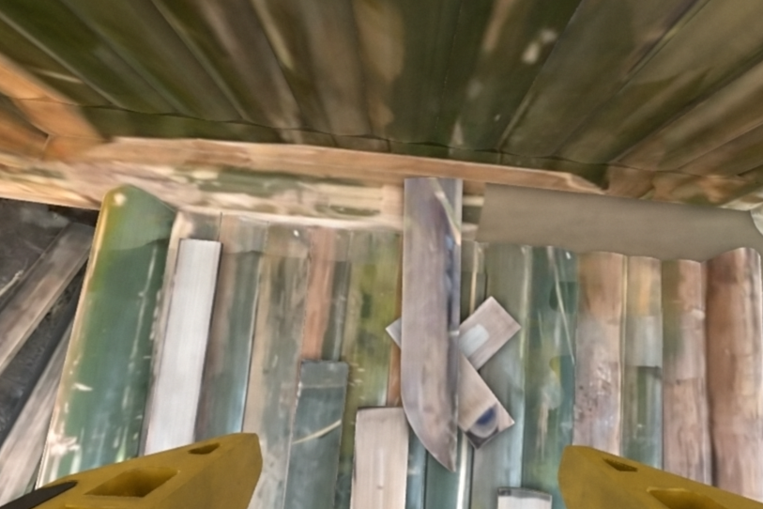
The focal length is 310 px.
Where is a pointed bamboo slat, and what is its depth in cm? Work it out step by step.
Position in the image: (442, 315)
Edge pixels: (427, 450), (433, 177)
Size in the image = sqrt((433 - 427)**2 + (450 - 177)**2) = 273 px
True size ~ 26.0 cm
Depth = focal length * true size / size in the image = 310 * 26.0 / 273 = 29.5 cm
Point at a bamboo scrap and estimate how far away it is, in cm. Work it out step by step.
Position in the image: (305, 460)
Edge pixels: (287, 475), (335, 481)
Size in the image = sqrt((335 - 287)**2 + (481 - 475)**2) = 48 px
True size ~ 4.7 cm
Depth = focal length * true size / size in the image = 310 * 4.7 / 48 = 30.4 cm
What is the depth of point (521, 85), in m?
0.20
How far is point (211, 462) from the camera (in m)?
0.07
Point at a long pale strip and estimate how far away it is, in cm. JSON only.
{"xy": [190, 260], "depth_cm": 31.3}
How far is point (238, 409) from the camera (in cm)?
31.7
